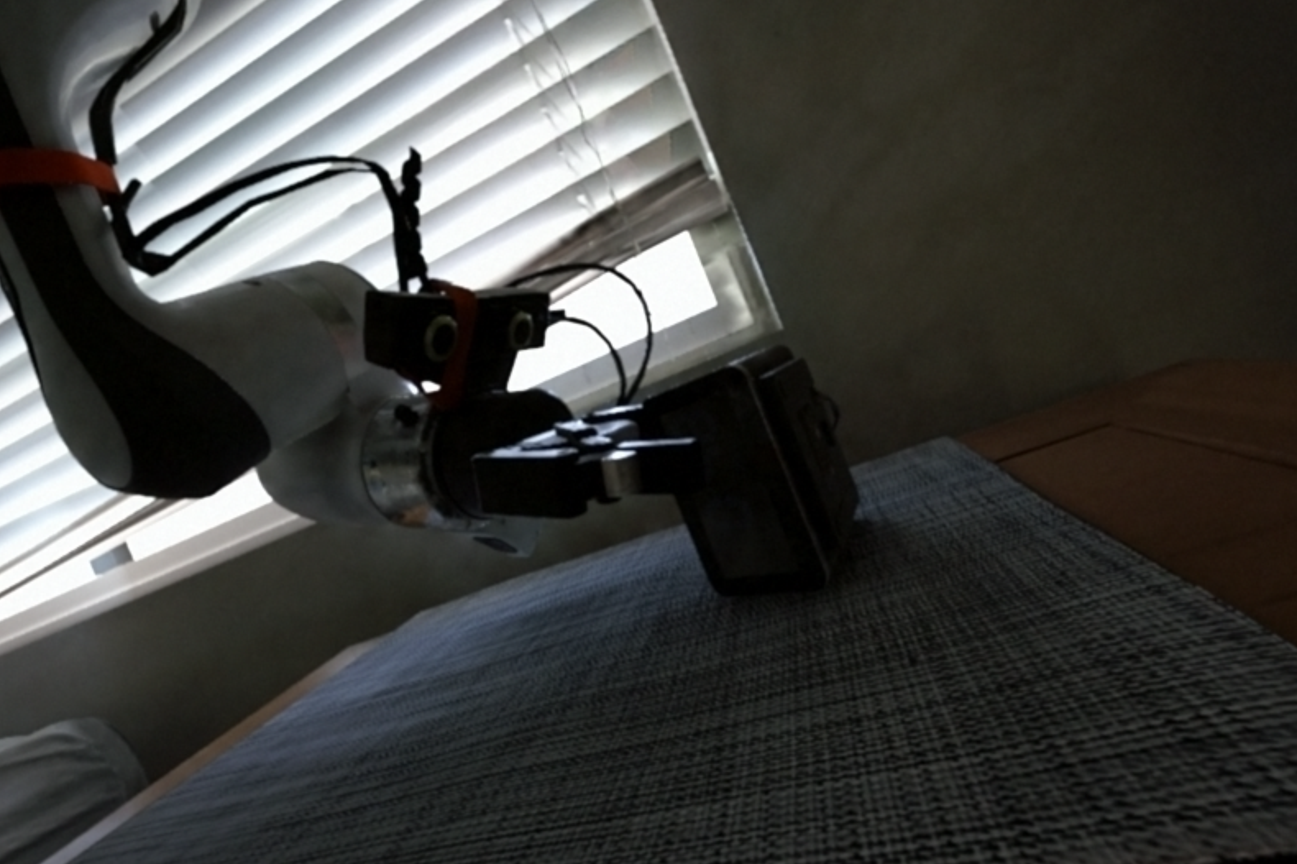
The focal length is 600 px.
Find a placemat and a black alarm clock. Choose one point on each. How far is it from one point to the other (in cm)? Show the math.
Placemat: at (1146, 736), depth ≈ 11.5 cm
Black alarm clock: at (747, 547), depth ≈ 25.7 cm
Offset across the image ≈ 5.1 cm
Depth offset = 25.7 − 11.5 = 14.2 cm
Distance = √(offset across the image² + depth offset²) = √(5.1² + 14.2²) = 15.1 cm
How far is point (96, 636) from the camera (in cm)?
69.8
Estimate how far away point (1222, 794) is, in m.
0.099
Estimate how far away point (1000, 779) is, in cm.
12.0
